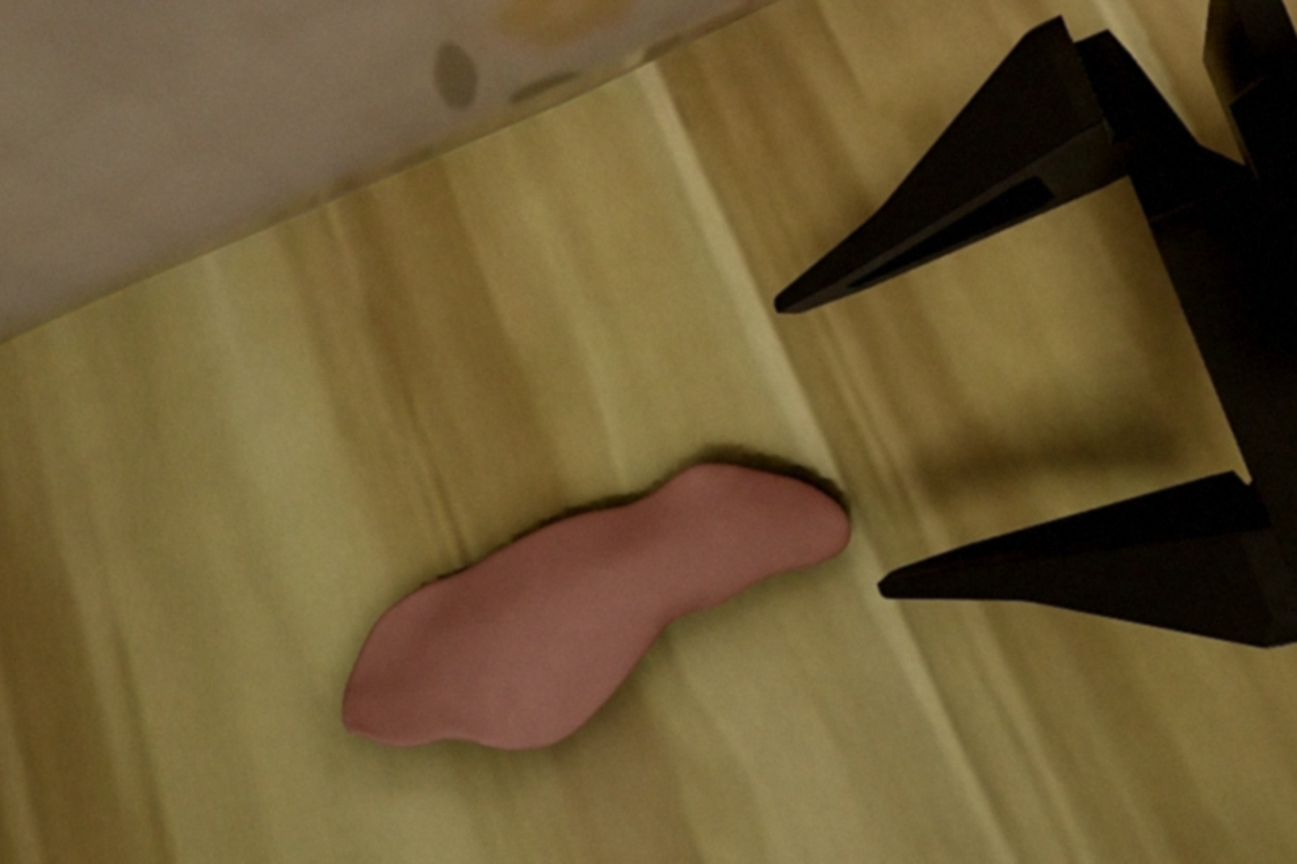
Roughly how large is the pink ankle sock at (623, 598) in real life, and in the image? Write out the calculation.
Actual size ≈ 14.9 cm
Opposite edges: (350, 733), (829, 497)
Size in pixels = √((829 - 350)² + (733 - 497)²) = 534 px
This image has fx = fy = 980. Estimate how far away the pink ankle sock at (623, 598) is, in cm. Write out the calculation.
Depth = focal length × actual size / size in pixels = 980 × 14.9 / 534 = 27.3 cm
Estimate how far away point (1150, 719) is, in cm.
26.7
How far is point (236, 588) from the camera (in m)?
0.307
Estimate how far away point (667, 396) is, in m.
0.302
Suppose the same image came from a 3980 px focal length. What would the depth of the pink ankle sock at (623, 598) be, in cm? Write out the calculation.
Depth = focal length × actual size / size in pixels = 3980 × 14.9 / 534 = 111.1 cm
